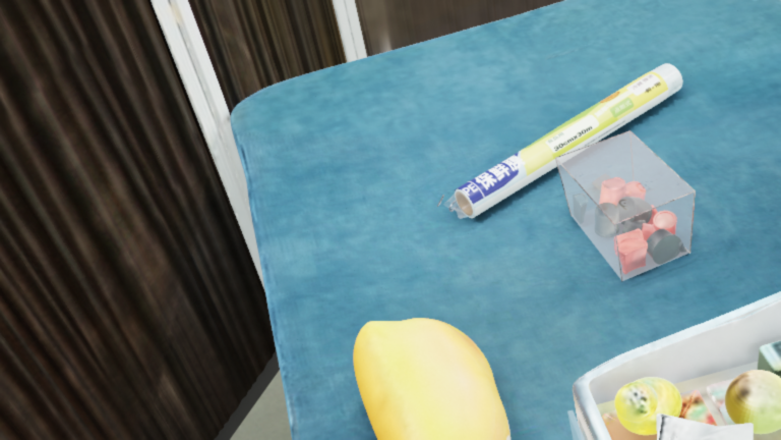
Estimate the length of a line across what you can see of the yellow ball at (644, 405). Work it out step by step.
True size ≈ 3.6 cm
Opposite edges: (621, 423), (673, 384)
Size in the image = √((673 − 621)² + (423 − 384)²) = 65 px
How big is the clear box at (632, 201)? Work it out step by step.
True size ≈ 13.1 cm
Opposite edges: (606, 139), (659, 265)
Size in the image = √((659 − 606)² + (265 − 139)²) = 137 px
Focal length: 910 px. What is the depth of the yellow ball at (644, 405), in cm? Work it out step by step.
Depth = focal length × true size ÷ size in the image = 910 × 3.6 ÷ 65 = 50.4 cm
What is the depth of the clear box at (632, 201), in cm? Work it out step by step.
Depth = focal length × true size ÷ size in the image = 910 × 13.1 ÷ 137 = 87.0 cm
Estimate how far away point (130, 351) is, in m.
1.14
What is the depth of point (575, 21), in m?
1.19
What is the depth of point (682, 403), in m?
0.52
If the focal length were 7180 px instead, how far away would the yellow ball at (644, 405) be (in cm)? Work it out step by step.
Depth = focal length × true size ÷ size in the image = 7180 × 3.6 ÷ 65 = 397.7 cm
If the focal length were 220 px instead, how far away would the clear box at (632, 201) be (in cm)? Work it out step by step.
Depth = focal length × true size ÷ size in the image = 220 × 13.1 ÷ 137 = 21.0 cm
